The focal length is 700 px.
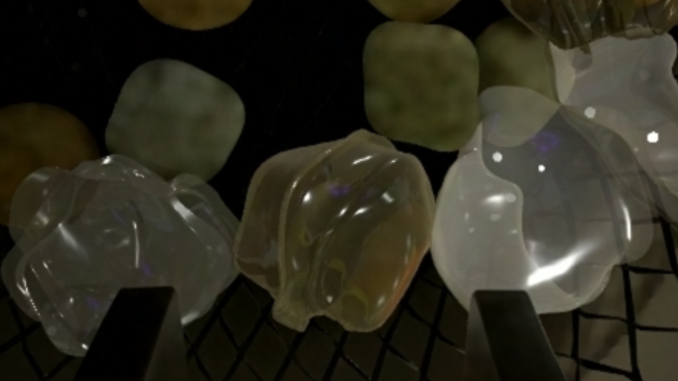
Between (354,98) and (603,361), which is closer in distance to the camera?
(354,98)

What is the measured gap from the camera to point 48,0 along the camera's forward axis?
13.2 centimetres

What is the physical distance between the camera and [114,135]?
132 mm

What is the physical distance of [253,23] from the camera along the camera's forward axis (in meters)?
0.138

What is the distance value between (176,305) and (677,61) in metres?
0.118

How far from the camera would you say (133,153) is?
133mm

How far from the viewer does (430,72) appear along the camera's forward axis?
130 mm

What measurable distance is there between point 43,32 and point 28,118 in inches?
0.64

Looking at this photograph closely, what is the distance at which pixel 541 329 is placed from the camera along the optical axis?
8.1 cm

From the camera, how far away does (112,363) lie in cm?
7.4

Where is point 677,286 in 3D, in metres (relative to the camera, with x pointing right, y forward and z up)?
(0.085, 0.176, -0.024)

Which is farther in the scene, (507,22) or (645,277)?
(645,277)

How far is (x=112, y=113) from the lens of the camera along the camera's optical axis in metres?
0.131

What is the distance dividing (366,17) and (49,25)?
6.0 centimetres

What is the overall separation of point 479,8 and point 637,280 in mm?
82

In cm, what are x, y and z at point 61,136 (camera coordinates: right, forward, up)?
(-5.2, 13.2, 1.0)

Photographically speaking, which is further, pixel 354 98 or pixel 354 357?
pixel 354 357
